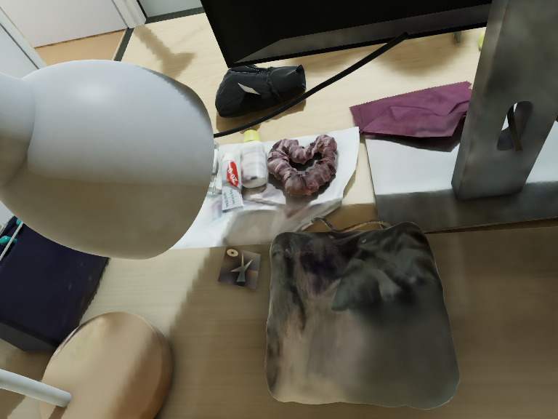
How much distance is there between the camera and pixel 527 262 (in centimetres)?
40.3

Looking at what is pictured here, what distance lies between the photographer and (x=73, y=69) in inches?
7.94

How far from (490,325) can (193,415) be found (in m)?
0.30

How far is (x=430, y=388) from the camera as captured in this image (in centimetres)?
34.3

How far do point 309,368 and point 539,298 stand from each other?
229 mm

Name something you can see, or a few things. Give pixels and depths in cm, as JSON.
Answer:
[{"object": "small dark card", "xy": [236, 270], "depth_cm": 46.7}, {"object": "purple scrunchie", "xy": [311, 177], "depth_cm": 50.3}, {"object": "purple cloth", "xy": [422, 110], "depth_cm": 52.8}, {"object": "black pouch", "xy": [238, 95], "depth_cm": 59.2}, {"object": "white desk lamp", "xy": [104, 121], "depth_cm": 19.1}]

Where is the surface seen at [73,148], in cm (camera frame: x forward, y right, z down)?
(18.6, -9.5, -2.8)

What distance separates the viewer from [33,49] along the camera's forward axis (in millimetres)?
1534

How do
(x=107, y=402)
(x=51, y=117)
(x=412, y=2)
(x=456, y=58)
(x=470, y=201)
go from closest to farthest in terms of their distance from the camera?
(x=51, y=117)
(x=412, y=2)
(x=107, y=402)
(x=470, y=201)
(x=456, y=58)

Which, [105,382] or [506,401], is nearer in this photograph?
[506,401]

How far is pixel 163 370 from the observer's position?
40.4 centimetres

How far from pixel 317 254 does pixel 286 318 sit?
7.6 centimetres

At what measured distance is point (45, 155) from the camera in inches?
7.26

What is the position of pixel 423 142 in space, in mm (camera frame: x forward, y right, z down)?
(516, 185, -85)

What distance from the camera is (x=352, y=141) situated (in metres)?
0.54

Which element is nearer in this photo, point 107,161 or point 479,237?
point 107,161

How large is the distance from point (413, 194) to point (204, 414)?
0.33m

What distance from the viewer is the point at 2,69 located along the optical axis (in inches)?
55.28
